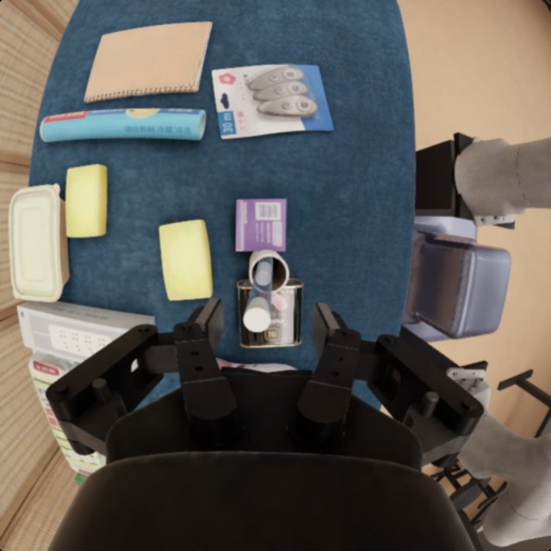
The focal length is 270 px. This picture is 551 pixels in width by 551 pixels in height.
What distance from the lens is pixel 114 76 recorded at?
30.3cm

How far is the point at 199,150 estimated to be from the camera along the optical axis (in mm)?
359

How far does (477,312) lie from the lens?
17.72 inches

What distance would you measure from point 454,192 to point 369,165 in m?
0.192

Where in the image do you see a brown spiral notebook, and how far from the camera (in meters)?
(132,65), 0.302 meters

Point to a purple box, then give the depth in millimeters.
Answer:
[255,225], 346 millimeters

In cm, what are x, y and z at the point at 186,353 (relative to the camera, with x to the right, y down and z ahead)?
(-2.9, 2.5, 8.1)

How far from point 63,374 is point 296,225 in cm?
46.6

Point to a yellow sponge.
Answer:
(81, 198)

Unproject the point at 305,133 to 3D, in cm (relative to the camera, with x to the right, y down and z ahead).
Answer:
(4.6, -21.9, 37.0)

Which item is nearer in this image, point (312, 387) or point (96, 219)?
point (312, 387)

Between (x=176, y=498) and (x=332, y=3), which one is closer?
(x=176, y=498)

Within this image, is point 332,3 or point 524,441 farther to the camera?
point 332,3

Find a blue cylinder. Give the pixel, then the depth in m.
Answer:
(188, 122), 0.309 m

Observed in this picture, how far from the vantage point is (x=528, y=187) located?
0.257 metres

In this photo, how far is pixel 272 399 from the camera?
2.78 inches

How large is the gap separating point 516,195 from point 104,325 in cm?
66.2

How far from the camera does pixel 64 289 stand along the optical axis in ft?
1.221

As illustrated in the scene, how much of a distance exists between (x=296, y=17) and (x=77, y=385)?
0.568 meters

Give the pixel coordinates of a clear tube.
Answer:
(264, 275)

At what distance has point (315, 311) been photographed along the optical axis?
147 millimetres

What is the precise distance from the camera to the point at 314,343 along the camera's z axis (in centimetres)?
14.4
